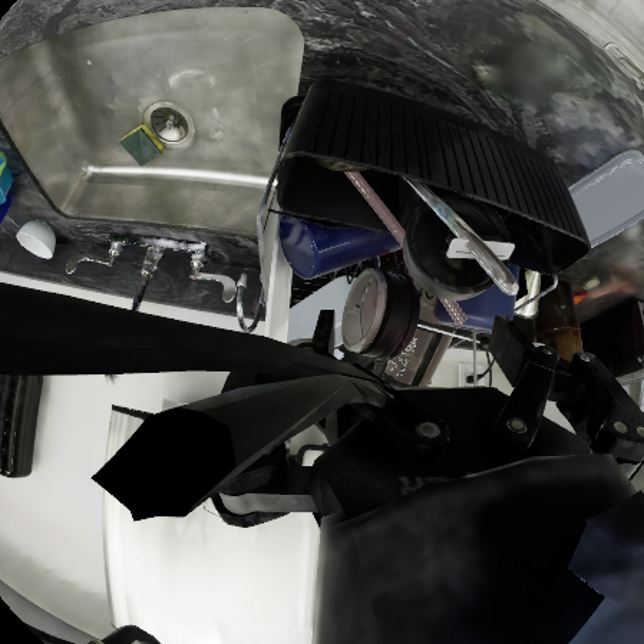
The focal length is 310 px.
Would the hand remain short of the thin rod located at 398,233 following a 1.9 inches forward move along its axis? -> Yes
how much left or right till im lined up with the metal bar located at 508,287
Tell me briefly. -> Approximately 2.3 inches right.
Need to align with the plastic lid located at 614,212: what's my horizontal and vertical correction? Tell me briefly. -> The offset is 14.5 inches right and 2.8 inches up.
How far away is the surface at 304,550 from the hand's fingertips? Tell me briefly. -> The gap is 13.4 inches.
Before grasping the surface at 296,194, should you move the gripper right? -> No
I'm aiming for the surface at 456,235: left or right from here? Tell me briefly. -> My answer: right.
Determine the vertical component, in the gripper camera image, of the metal bar located at 508,287's offset from the gripper's pointing line. Tell me briefly. -> I'd say 0.7 inches up.
